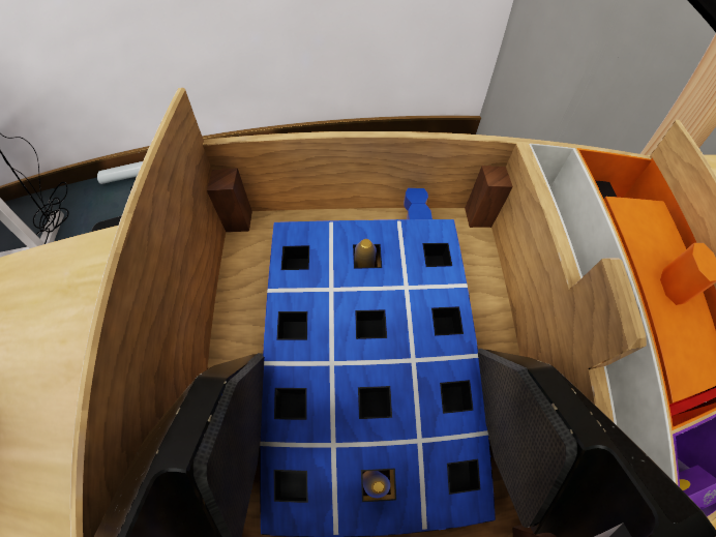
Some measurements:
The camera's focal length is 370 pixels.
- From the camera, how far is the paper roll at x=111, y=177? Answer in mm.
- 991mm
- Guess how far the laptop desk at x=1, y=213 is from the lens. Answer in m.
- 0.673m
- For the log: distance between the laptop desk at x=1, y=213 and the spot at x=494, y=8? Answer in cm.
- 142.9cm
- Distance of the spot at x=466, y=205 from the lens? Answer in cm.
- 14.2cm
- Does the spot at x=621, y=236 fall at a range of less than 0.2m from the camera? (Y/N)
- Y
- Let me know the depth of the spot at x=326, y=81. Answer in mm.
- 912mm
